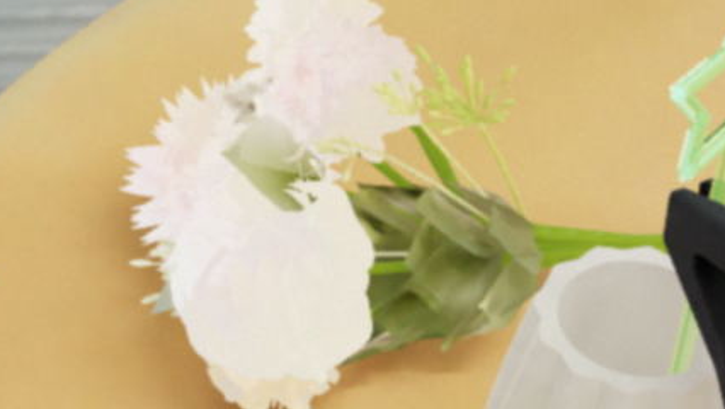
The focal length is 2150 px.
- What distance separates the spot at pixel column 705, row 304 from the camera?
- 45.9 cm or so.
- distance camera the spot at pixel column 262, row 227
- Depth: 68.9 cm.
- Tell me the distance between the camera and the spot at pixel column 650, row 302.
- 51.1 cm.
